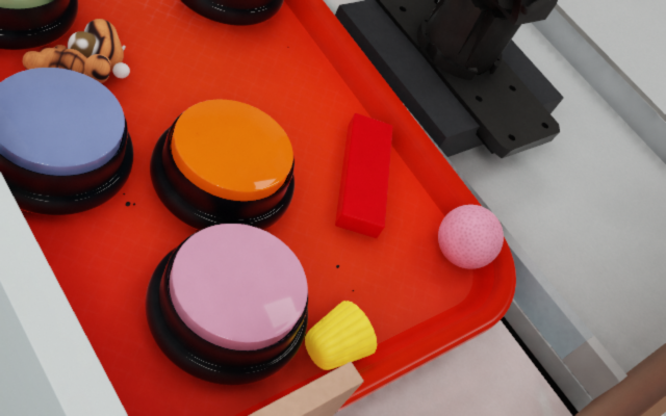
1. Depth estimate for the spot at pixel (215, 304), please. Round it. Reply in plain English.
Its depth is about 37cm.
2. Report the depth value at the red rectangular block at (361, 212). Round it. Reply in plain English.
It's roughly 47cm from the lens.
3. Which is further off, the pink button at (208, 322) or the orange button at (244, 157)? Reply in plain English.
It would be the orange button.
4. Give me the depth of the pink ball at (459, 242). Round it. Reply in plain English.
The pink ball at (459, 242) sits about 47cm away.
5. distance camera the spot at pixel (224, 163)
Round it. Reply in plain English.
Depth: 43cm.
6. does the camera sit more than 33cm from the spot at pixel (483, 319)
yes
